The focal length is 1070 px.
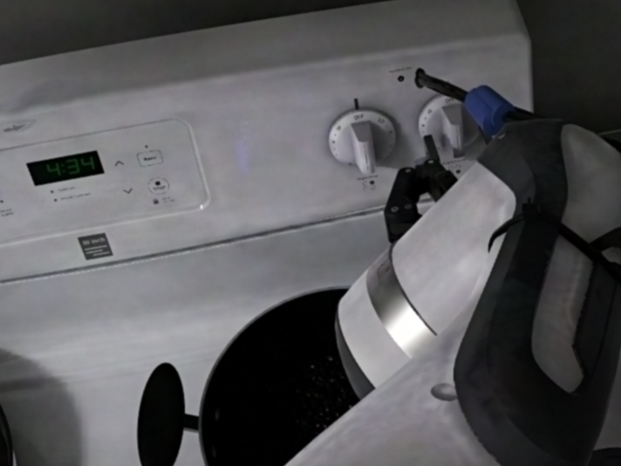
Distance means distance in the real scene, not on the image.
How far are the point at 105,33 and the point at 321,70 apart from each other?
0.201 m

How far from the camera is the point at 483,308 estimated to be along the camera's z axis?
0.400 m

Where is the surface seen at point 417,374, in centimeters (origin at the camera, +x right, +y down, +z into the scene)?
(3.8, 5.0, 38.2)

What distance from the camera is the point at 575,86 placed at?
3.379ft

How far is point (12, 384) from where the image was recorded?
39.89 inches

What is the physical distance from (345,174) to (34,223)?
25.9 centimetres

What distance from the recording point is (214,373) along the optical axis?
85.9 centimetres

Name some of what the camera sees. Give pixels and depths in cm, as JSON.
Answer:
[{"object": "stove knob", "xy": [366, 141], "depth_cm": 82.3}]

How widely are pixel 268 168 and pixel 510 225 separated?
431 millimetres

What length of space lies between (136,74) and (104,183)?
9.7 centimetres

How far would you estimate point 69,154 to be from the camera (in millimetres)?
847

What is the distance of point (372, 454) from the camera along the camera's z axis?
35.4 cm

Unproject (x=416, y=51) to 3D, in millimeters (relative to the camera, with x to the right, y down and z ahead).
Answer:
(81, -138, 817)

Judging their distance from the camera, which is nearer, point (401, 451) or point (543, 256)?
point (401, 451)

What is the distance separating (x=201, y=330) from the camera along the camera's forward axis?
1.014 metres

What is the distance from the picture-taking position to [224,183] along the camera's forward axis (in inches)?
34.45

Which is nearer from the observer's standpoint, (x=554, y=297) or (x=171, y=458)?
(x=554, y=297)

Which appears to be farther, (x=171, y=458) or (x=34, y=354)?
(x=34, y=354)
